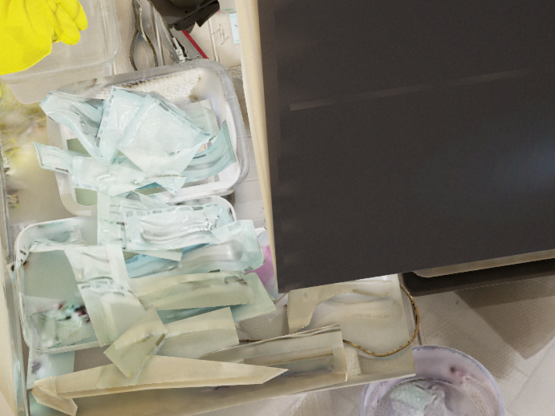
Q: Tell me the distance between the camera and the yellow rubber gloves at (46, 17). (Unit: centimeters) Say it as you would aloud.
A: two hundred twenty-two centimetres
Q: In this photo, does the pouch at (199, 171) lie less than 130 centimetres from the point the shot was taken from?
A: no
Q: Report the depth value at the pale purple waste bin at (484, 392). (Unit: centimeters) Say it as you would aloud.
A: two hundred ninety-two centimetres
